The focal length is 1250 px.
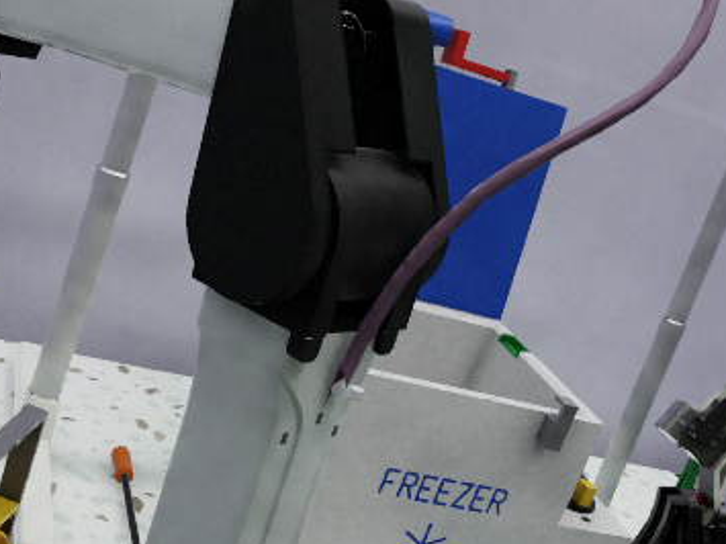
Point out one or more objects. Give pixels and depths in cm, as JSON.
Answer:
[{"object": "orange-handled rod", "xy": [119, 455], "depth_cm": 105.2}]

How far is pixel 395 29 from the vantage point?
49.8cm

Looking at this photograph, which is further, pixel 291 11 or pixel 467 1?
pixel 467 1

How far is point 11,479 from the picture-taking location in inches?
30.97

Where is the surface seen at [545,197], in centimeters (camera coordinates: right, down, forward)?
(20.1, -8.2, 139.8)

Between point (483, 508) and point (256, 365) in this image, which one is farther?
point (483, 508)

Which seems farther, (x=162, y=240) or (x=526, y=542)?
(x=162, y=240)

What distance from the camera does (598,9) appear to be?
1.336m

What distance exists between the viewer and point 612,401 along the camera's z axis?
1.530 metres

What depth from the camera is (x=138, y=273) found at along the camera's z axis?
1271 millimetres

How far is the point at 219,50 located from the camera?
0.486 m

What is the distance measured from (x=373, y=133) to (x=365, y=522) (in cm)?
46.5

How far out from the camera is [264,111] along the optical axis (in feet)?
1.489

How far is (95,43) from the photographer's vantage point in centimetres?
54.1

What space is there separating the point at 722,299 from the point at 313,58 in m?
1.174

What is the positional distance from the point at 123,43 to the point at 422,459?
0.473 meters

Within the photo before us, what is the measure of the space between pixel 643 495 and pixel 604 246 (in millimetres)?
294

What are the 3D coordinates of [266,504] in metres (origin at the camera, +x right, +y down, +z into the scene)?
(-0.038, 0.093, 0.496)
